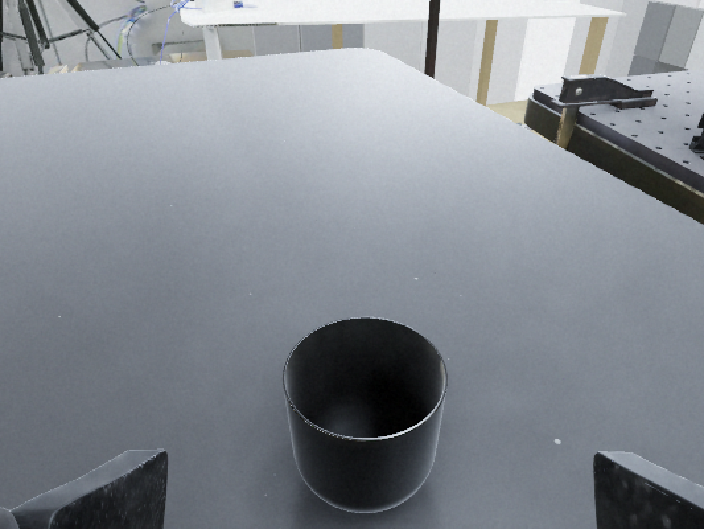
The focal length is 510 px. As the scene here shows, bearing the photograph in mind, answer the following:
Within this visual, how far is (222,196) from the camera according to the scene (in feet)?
1.258

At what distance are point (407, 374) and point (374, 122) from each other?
36.9cm

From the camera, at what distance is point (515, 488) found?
0.619 ft

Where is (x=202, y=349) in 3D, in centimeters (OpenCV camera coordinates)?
(-7.3, 4.2, 25.1)

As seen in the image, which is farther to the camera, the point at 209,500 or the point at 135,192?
the point at 135,192

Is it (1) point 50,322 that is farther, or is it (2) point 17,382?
(1) point 50,322

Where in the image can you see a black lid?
[396, 377]

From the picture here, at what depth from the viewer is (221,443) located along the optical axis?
0.207 metres

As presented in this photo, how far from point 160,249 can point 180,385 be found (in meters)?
0.121

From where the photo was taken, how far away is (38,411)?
221 millimetres

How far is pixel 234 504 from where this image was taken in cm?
18.6

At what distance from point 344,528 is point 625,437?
0.120 meters

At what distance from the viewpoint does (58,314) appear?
274 mm

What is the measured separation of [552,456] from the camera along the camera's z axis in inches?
7.84

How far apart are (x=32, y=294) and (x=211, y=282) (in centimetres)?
9.8

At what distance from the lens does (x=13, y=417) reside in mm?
219

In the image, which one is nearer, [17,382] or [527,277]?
[17,382]

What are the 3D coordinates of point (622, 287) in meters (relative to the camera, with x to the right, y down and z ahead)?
(0.155, 0.013, 0.287)
